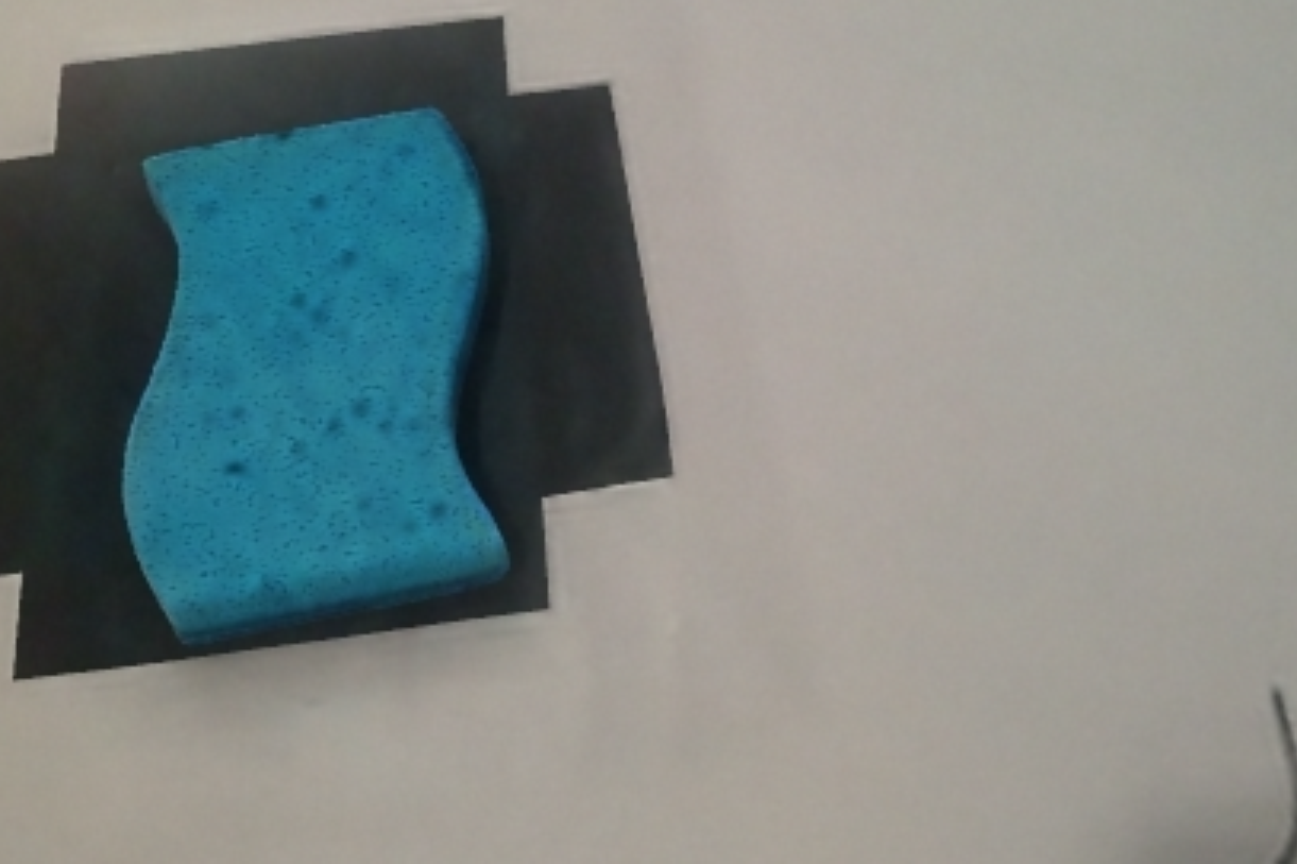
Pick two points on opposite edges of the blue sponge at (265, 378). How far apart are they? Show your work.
Actual size ≈ 6.4 cm
Edge pixels: (147, 386), (467, 366)
Apparent size = √((467 − 147)² + (386 − 366)²) = 321 px
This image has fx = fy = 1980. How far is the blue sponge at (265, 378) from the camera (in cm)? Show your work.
Distance = focal length × actual size ÷ apparent size = 1980 × 6.4 ÷ 321 = 39.5 cm
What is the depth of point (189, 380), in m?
0.402
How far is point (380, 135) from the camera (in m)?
0.439
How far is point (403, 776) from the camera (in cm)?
37.3
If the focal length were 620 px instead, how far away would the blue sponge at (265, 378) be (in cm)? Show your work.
Distance = focal length × actual size ÷ apparent size = 620 × 6.4 ÷ 321 = 12.4 cm
